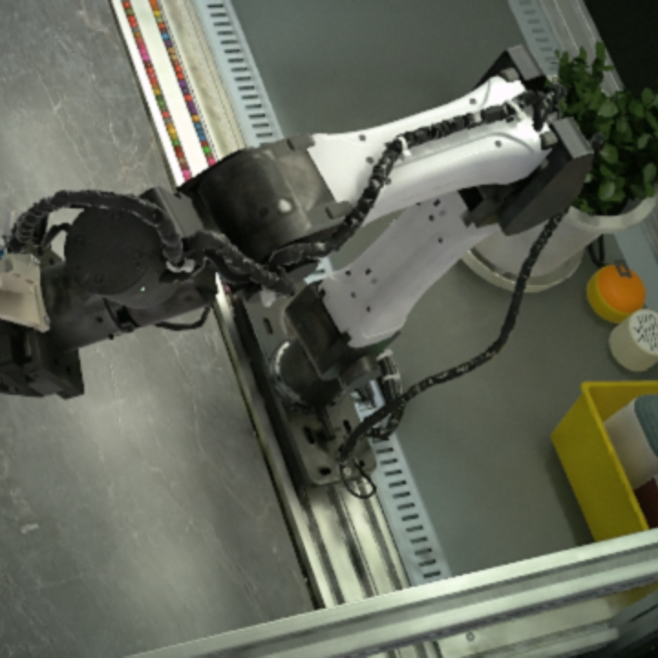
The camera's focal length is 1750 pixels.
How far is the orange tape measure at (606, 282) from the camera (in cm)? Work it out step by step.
Actual size: about 5.1 cm
Edge pixels: (588, 298), (626, 265)
Size in the image = sqrt((626 - 588)^2 + (298 - 265)^2) = 50 px
Distance = focal length * actual size / size in the image = 1750 * 5.1 / 50 = 178.5 cm
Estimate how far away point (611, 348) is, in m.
1.75
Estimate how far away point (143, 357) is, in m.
1.55
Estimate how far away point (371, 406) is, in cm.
162.6
